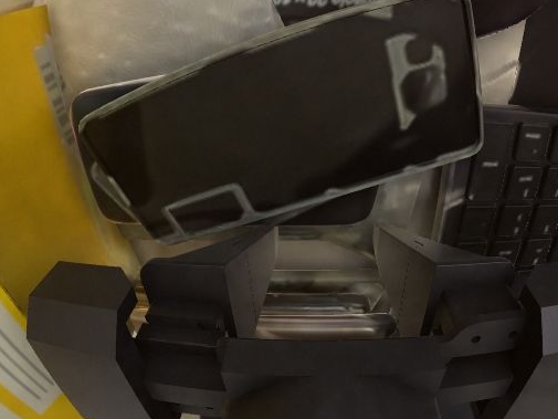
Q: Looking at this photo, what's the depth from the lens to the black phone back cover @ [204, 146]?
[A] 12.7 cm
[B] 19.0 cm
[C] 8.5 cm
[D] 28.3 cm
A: [A] 12.7 cm
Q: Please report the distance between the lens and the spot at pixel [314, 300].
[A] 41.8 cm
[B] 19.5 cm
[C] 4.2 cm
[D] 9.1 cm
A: [B] 19.5 cm
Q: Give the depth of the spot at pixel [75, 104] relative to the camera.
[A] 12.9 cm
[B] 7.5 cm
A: [A] 12.9 cm
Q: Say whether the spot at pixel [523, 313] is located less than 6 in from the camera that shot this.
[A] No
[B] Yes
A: [B] Yes
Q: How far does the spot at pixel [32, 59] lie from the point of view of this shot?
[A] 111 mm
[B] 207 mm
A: [A] 111 mm
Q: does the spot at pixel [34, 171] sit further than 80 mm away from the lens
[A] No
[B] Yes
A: [B] Yes
